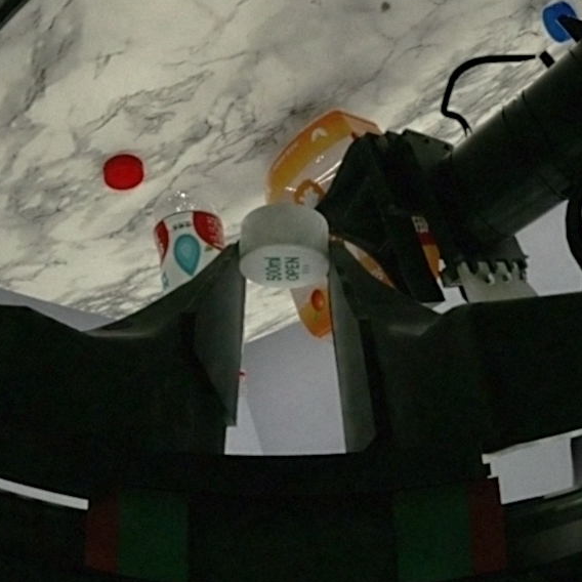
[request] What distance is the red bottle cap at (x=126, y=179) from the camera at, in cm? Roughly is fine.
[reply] approximately 30cm
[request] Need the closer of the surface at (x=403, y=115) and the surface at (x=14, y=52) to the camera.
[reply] the surface at (x=14, y=52)
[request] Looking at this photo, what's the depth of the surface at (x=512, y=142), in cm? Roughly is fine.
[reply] approximately 17cm
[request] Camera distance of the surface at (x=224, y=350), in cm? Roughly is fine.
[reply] approximately 11cm
